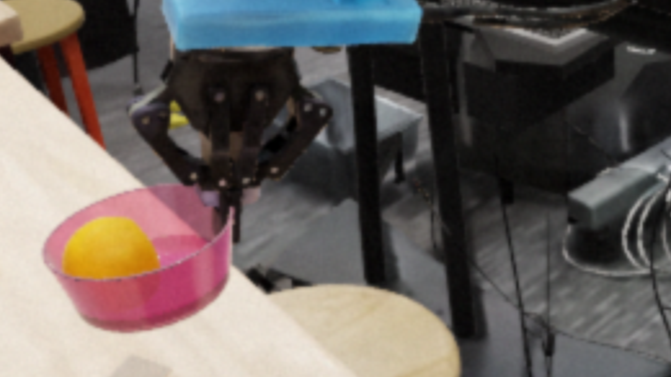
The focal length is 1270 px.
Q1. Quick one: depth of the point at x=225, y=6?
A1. About 65.1 cm

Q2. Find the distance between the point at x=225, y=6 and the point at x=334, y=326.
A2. About 90.1 cm

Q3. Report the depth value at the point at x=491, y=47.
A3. About 207.8 cm

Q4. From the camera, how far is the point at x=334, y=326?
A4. About 151.3 cm

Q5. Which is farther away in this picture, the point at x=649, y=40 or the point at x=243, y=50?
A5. The point at x=649, y=40

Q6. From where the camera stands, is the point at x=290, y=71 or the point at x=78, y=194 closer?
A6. The point at x=290, y=71

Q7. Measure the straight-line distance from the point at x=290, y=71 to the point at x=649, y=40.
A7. About 113.3 cm

